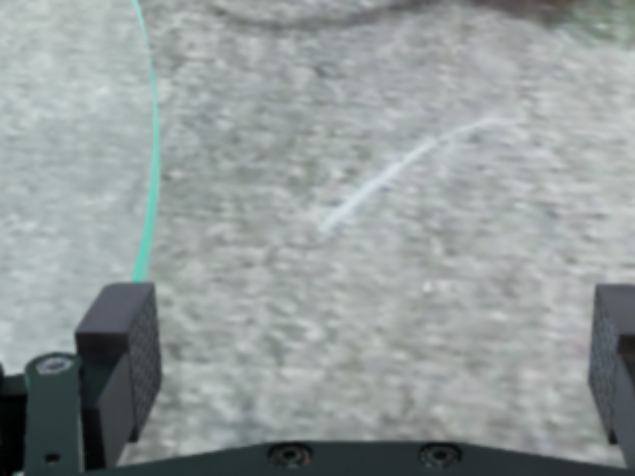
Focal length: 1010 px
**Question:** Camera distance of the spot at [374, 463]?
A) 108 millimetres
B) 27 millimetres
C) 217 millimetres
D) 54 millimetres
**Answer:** A

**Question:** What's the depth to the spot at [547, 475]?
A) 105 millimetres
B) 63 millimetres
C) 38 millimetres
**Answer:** A

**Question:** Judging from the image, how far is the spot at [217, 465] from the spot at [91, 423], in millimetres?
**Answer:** 32 millimetres.

